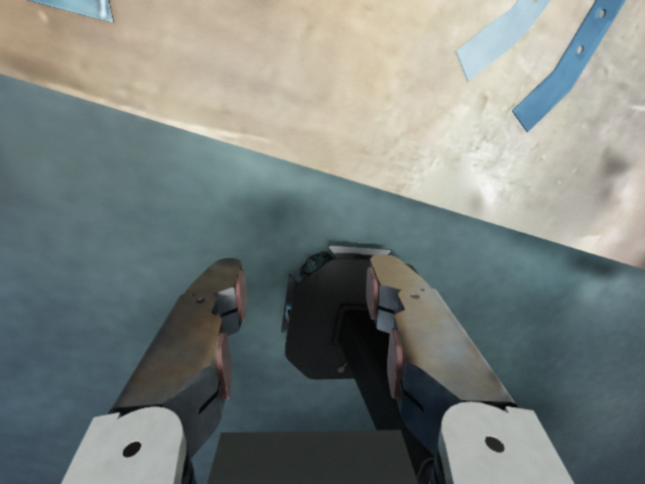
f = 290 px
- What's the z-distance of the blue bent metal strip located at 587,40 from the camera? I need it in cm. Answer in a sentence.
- It's 34 centimetres away.
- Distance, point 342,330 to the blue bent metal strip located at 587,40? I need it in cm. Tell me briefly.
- Just about 92 centimetres.
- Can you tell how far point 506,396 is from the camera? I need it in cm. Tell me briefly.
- Somewhere near 11 centimetres.
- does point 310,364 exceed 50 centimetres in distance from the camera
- yes
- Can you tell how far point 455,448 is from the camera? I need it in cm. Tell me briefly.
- Looks like 9 centimetres.
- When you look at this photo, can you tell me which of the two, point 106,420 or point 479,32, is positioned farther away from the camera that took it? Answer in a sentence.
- The farther one is point 479,32.
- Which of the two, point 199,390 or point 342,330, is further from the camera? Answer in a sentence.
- Point 342,330 is deeper.
